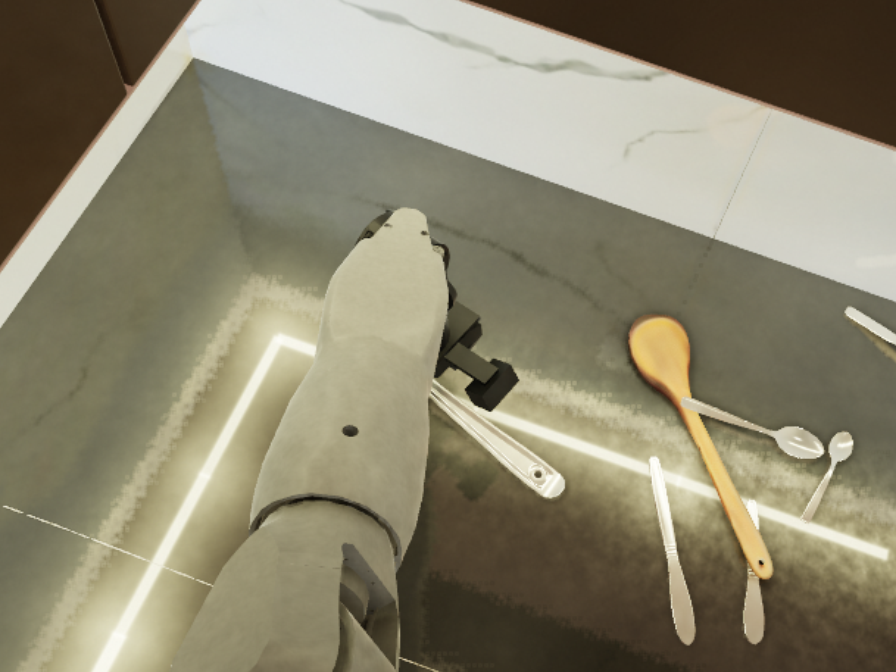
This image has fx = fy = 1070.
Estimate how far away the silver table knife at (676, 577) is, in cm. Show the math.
Actual size: about 18.8 cm
Edge pixels: (656, 457), (688, 645)
Apparent size = sqrt((688 - 656)^2 + (645 - 457)^2) = 191 px
Depth = focal length * actual size / apparent size = 1070 * 18.8 / 191 = 105.3 cm
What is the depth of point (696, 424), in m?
1.129
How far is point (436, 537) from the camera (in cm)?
104.5
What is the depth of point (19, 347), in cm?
108.9
